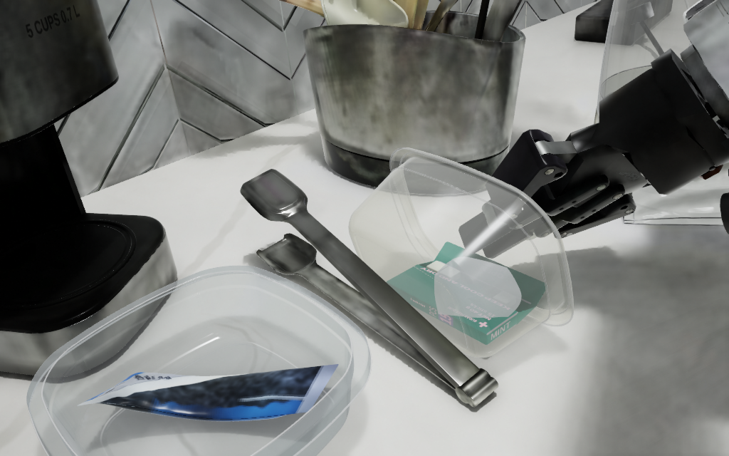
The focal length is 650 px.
The snack bar near <289, 392> is how far from the silver utensil near <416, 333>? No need to be exact. Write numbers in words. Nine centimetres
how far away is the clear container near <480, 229> from the camera in this shot
No need to be exact. Write numbers in words. Thirty-seven centimetres
what is the distance from camera to the spot at <712, 249> minus the distance to the snack bar near <289, 392>
No need to be exact. Write numbers in words. Eleven centimetres
Say the depth of the silver utensil near <416, 333>. No need to be exact. Write numbers in words. Forty-one centimetres
Figure out whether the spot at <347, 161> or the spot at <186, 402> is nearer the camera. The spot at <186, 402>
What is the true 3D distance from the clear container near <480, 229> to the spot at <712, 249>? No need to be exact. Write numbers in words. Twenty-four centimetres
